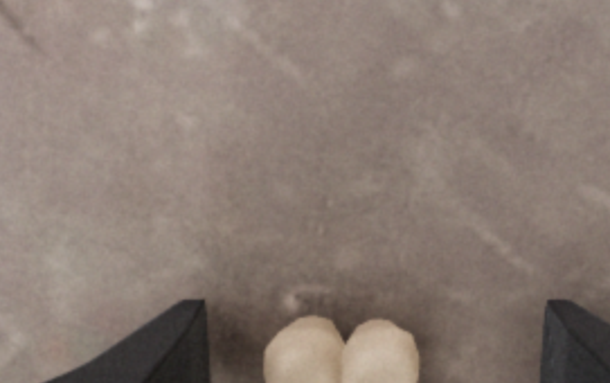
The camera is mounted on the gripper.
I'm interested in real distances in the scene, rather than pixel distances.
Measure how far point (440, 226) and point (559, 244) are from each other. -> 1.4 cm
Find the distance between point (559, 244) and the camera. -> 16.4 cm
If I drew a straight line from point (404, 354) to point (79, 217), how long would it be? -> 3.9 cm
